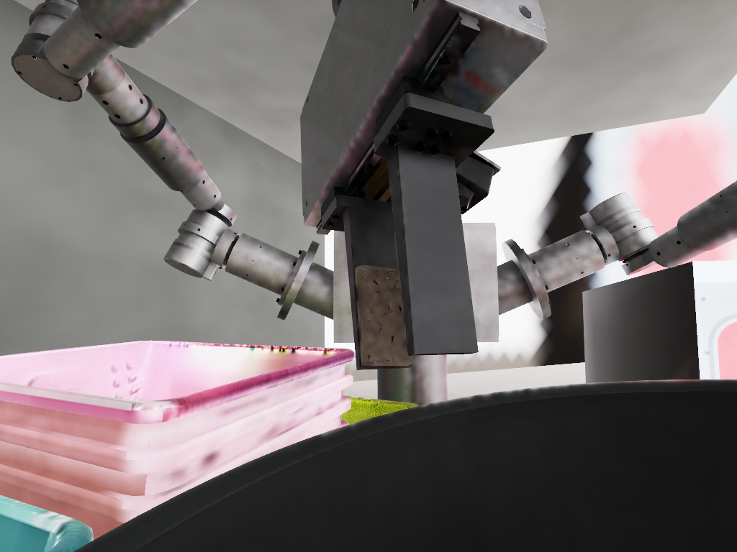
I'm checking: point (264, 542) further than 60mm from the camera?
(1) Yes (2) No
(1)
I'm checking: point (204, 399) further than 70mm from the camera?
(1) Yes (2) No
(1)
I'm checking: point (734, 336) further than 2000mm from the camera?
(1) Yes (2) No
(2)
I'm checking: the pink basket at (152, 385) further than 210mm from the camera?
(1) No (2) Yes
(2)
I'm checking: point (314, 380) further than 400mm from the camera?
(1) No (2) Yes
(1)
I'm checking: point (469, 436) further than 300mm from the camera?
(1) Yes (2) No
(2)
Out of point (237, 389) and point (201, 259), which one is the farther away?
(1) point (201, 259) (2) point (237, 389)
(1)
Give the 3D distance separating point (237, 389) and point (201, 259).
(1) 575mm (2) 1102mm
(1)
